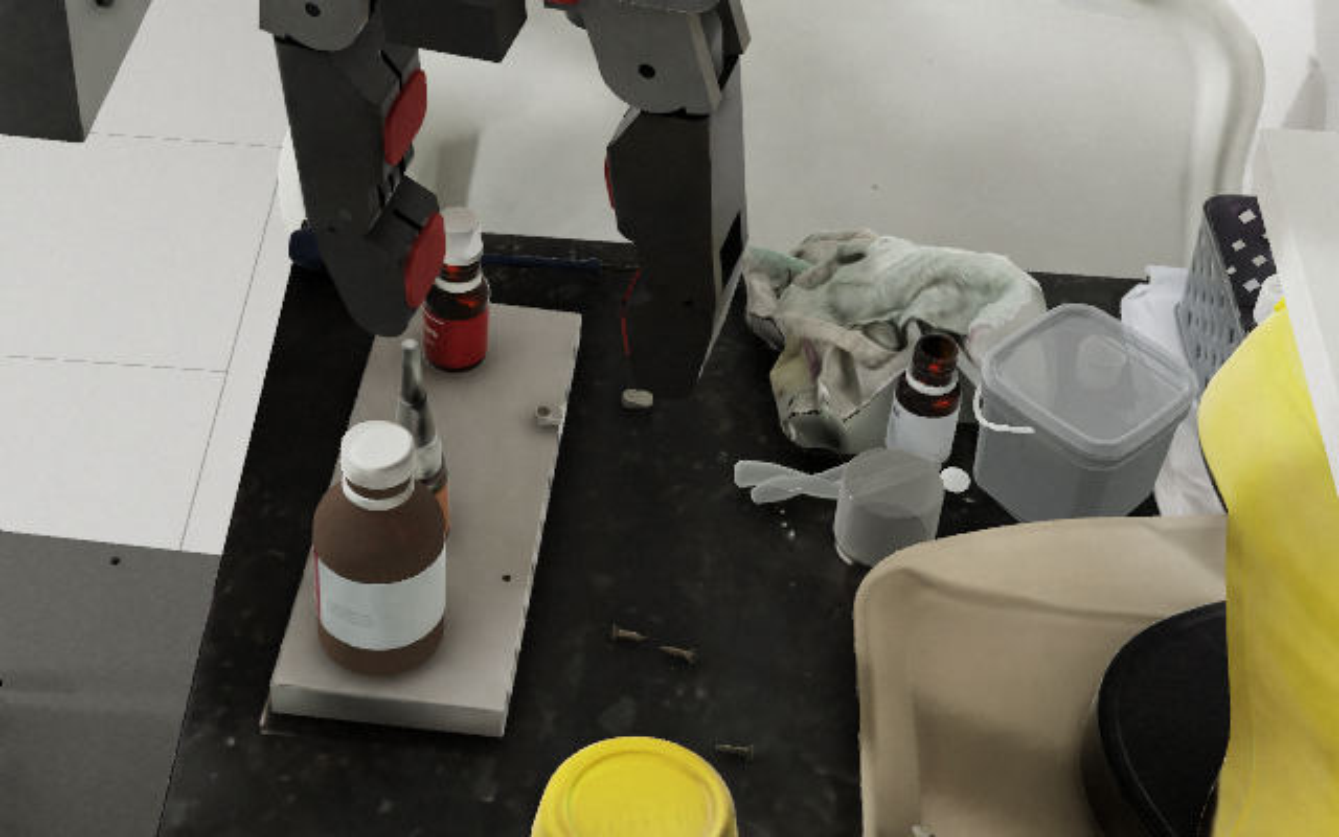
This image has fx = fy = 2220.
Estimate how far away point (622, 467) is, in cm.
106.8
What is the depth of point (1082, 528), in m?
1.015
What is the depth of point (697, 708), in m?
0.962
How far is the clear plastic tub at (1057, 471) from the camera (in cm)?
104.3
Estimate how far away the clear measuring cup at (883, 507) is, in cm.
100.1
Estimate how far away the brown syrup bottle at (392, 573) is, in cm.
91.5
